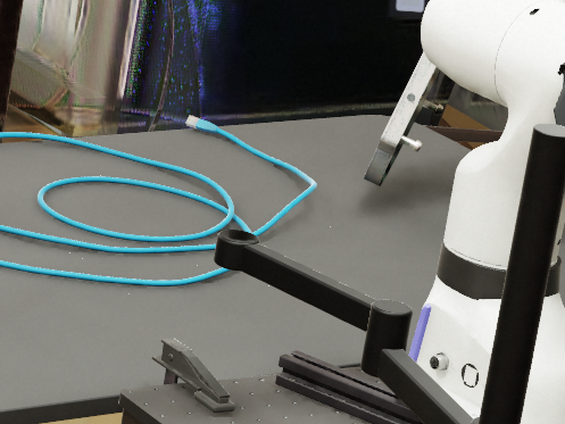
The scene depth at the spot at pixel [39, 379] is three hundred fifty-four centimetres.
The distance from the camera to the slotted plate @ [410, 108] is four hundred nine centimetres.
The distance from the camera to the spot at pixel [243, 305] is three hundred eighty-three centimetres.
Measured from the camera, the spot at pixel [232, 283] is three hundred eighty-nine centimetres away.
The spot at pixel [562, 98] is at a depth of three hundred thirty-three centimetres.
